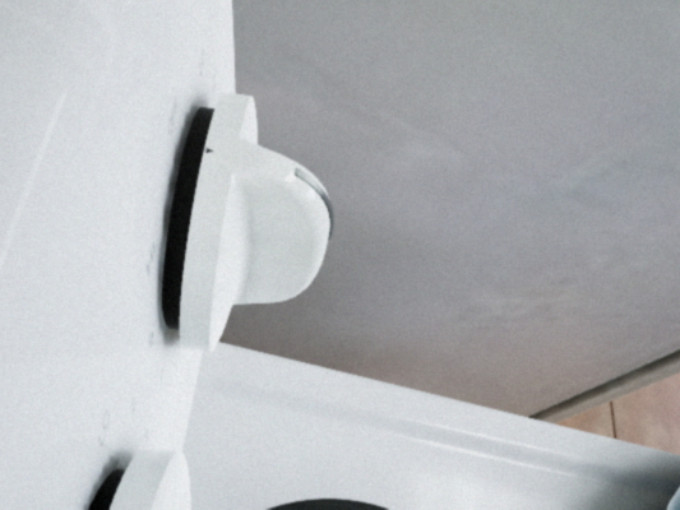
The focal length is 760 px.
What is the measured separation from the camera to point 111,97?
9.4 centimetres

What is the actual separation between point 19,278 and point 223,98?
2.82 inches

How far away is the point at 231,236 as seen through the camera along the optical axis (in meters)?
0.130

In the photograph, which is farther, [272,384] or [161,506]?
[272,384]

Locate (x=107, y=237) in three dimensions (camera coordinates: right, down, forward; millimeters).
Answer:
(-30, -2, 98)

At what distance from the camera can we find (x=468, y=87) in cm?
49.7

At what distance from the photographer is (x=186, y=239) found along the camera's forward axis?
0.129 metres

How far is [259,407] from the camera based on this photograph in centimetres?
33.8

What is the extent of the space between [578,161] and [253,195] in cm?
46.8

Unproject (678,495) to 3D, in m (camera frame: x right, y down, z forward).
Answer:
(0.171, 0.121, 0.379)

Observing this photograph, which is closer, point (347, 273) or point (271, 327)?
point (347, 273)

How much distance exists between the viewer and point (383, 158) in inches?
22.36

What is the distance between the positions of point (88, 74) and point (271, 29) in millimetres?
399

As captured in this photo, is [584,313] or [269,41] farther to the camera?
[584,313]

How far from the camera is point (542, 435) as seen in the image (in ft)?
1.285

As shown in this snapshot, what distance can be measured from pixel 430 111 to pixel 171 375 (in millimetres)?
396

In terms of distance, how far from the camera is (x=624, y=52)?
1.514 feet
